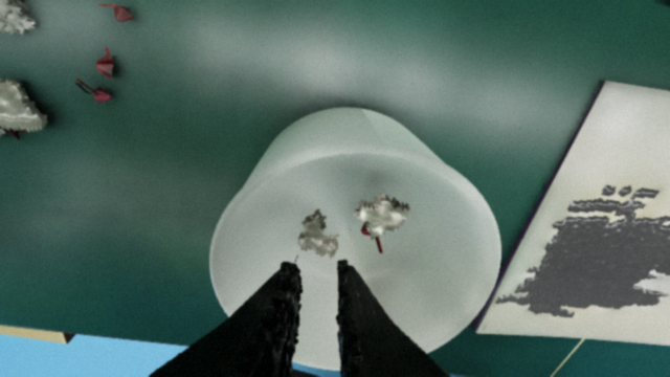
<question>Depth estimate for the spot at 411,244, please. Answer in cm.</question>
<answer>Approx. 11.4 cm</answer>
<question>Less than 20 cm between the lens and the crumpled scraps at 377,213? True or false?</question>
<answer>True</answer>
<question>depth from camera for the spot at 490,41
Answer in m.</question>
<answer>Approx. 0.115 m</answer>
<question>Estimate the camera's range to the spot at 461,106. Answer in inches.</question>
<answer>Approx. 5.0 in</answer>
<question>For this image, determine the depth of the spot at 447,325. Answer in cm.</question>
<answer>Approx. 10.0 cm</answer>
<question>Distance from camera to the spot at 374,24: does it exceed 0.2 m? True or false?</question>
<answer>False</answer>
